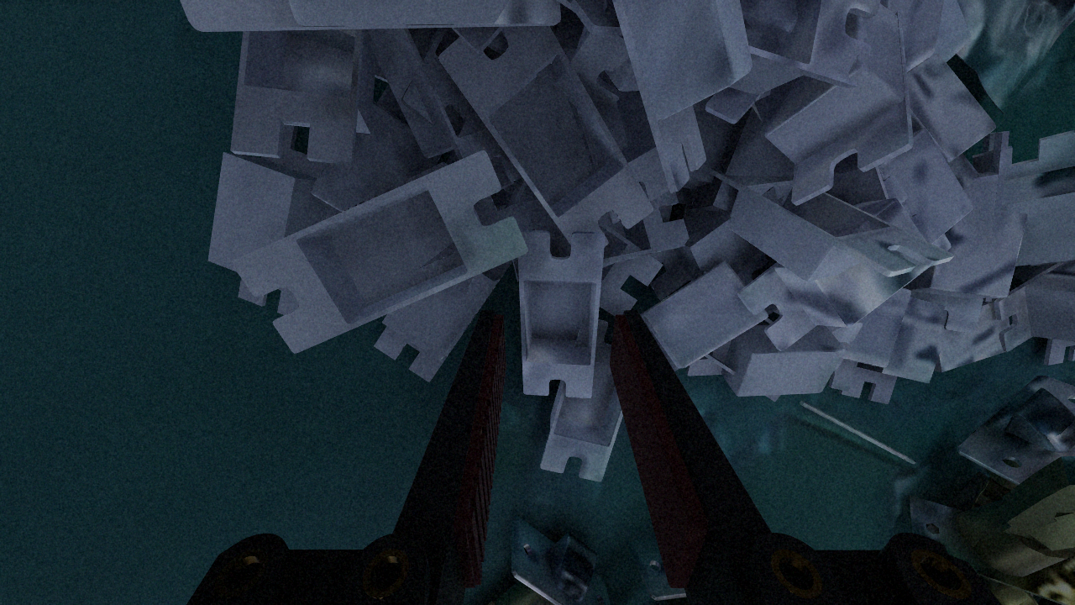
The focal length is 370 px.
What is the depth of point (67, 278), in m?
0.122
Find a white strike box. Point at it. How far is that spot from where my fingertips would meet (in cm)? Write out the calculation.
Where the fingertips would meet: at (559, 343), depth ≈ 12.7 cm
White strike box: at (553, 295), depth ≈ 12.9 cm
Forward = object depth - fingertip depth = 12.9 - 12.7 = 0.2 cm
Right of the fingertips ≈ -0.2 cm
Down from the fingertips ≈ -1.6 cm
Straight-line distance = √(forward² + right² + down²) = √(0.2² + (-0.2)² + (-1.6)²) = 1.6 cm
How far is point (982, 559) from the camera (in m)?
0.168
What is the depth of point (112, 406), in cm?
13.2
